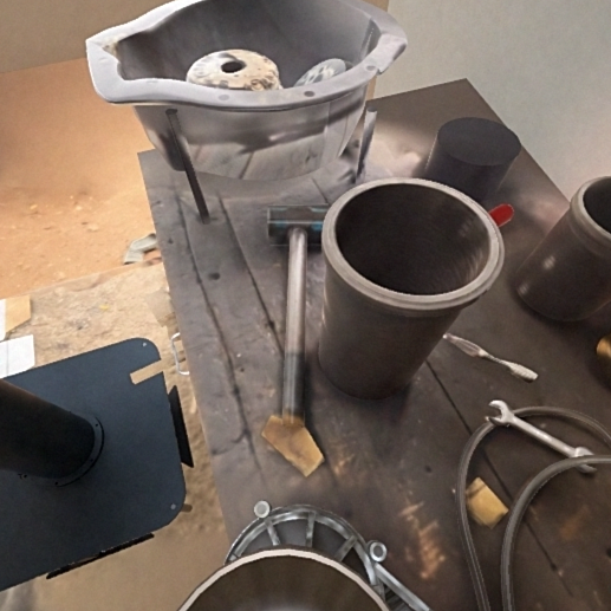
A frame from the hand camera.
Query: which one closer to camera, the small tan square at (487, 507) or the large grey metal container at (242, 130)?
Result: small tan square
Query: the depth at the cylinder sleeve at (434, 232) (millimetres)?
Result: 291
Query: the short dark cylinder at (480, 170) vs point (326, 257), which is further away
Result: short dark cylinder at (480, 170)
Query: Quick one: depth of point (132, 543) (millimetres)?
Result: 760
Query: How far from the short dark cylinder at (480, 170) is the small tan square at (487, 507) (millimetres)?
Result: 425
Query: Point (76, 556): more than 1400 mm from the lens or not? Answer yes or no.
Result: No
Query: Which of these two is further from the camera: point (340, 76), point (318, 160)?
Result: point (318, 160)
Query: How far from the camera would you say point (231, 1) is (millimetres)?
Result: 504
